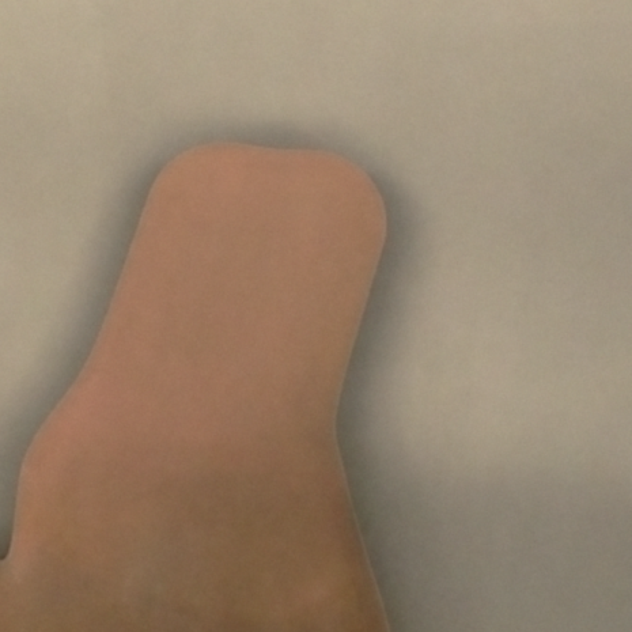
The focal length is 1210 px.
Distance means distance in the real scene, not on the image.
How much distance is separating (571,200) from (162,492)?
3.33 inches

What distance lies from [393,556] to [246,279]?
55 mm

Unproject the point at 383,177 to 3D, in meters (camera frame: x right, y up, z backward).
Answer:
(0.011, 0.023, -0.200)

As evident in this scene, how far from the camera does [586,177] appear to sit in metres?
0.201

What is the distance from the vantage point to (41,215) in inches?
7.78

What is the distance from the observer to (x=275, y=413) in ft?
0.558

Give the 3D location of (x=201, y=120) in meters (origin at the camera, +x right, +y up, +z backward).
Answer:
(-0.019, 0.032, -0.199)

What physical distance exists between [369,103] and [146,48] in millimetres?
38

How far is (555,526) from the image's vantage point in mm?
198

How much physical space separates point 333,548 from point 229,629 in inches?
0.72

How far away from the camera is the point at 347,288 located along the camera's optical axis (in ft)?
0.577

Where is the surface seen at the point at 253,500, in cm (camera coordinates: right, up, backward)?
(-0.8, -2.5, -16.6)

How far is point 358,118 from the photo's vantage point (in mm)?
200

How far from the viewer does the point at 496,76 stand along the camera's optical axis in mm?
201

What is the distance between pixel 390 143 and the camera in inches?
7.87

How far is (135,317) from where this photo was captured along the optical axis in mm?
172
